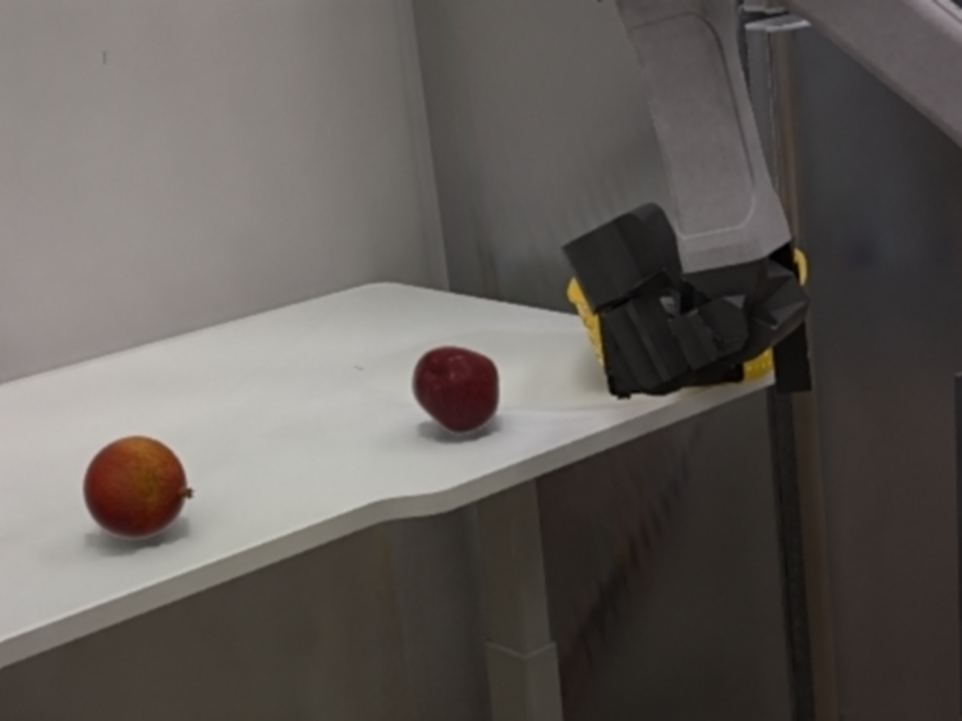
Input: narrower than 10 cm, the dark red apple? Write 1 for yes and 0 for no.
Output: 1
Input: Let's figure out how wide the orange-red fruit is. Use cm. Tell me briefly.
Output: Probably around 7.2 cm.
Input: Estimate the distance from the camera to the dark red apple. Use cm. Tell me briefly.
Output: I'd say 127.6 cm.
